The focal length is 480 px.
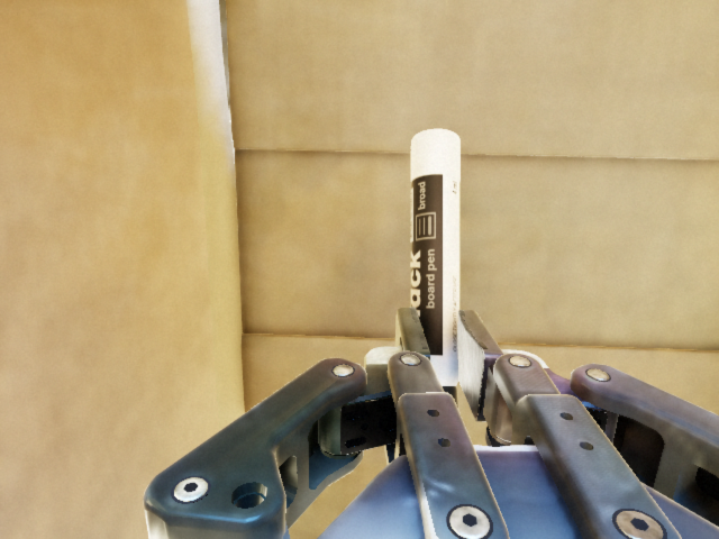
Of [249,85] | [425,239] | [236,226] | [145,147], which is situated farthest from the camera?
[236,226]

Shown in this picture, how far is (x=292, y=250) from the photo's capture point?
265 millimetres

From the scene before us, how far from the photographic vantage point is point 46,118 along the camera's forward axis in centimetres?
9.4

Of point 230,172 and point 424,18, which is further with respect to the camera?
point 230,172

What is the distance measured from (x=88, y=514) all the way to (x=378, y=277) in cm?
17.9

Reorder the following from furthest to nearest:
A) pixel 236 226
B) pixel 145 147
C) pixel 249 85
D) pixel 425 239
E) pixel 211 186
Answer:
pixel 236 226 → pixel 249 85 → pixel 211 186 → pixel 425 239 → pixel 145 147

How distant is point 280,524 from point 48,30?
0.102 m

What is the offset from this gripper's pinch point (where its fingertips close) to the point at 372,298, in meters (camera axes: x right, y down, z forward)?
(-0.019, -0.007, 0.101)

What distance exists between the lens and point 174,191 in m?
0.151

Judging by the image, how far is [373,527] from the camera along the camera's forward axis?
0.076 meters

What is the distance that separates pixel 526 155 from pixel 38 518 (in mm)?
239

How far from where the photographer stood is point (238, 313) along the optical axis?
272 millimetres

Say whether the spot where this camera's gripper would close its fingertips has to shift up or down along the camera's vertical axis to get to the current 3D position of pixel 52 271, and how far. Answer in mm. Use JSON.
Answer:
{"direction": "up", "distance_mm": 23}

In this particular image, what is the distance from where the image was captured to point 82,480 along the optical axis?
11.2 cm

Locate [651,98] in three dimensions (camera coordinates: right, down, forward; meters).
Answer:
(0.142, -0.084, 0.233)

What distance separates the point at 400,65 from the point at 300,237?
102 millimetres

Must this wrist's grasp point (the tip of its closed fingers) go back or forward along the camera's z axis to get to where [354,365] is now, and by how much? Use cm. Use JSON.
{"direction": "back", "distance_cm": 5.0}

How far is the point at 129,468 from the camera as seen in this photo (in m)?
0.133

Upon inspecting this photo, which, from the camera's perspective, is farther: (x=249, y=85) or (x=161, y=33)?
(x=249, y=85)

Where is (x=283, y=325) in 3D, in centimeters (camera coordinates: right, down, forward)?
(-4.4, 3.2, 27.8)

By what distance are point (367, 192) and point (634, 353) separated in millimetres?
177

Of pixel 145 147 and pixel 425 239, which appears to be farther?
pixel 425 239

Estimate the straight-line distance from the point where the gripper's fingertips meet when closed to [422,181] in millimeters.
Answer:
55

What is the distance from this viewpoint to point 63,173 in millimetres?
100

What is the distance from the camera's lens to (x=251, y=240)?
26.4 centimetres

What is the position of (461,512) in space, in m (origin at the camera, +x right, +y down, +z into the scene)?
(0.015, 0.036, 0.071)

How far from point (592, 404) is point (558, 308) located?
0.163 meters
